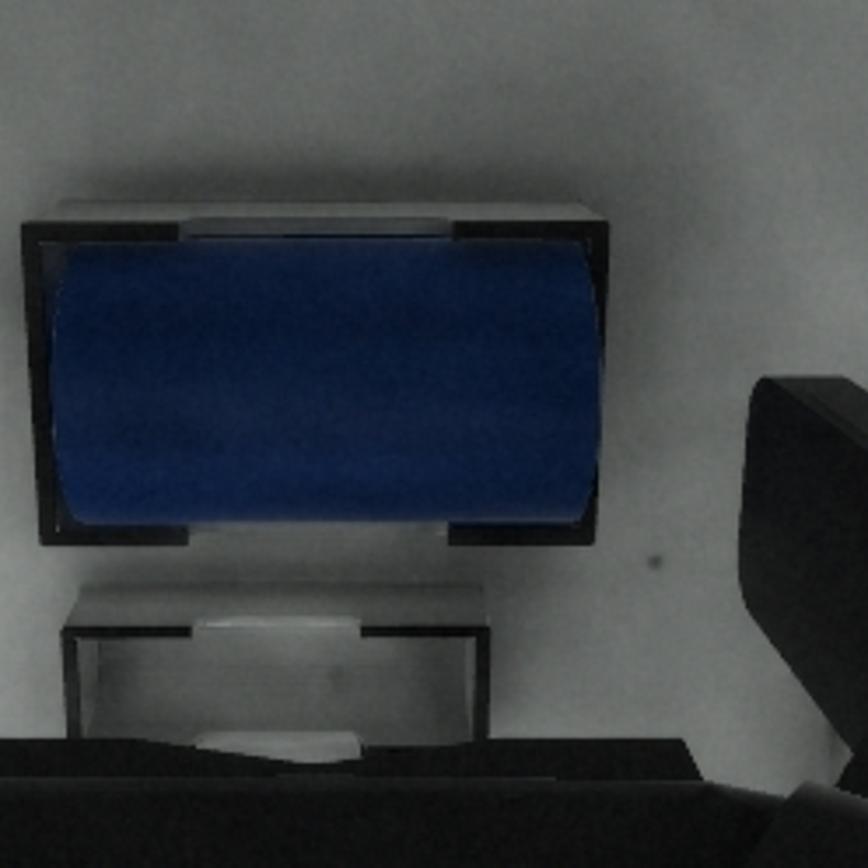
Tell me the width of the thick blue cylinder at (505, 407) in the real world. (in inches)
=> Somewhere near 1.2 inches.
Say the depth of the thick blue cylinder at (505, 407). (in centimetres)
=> Estimated at 13.5 centimetres.
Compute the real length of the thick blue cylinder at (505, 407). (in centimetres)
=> About 5.8 centimetres.
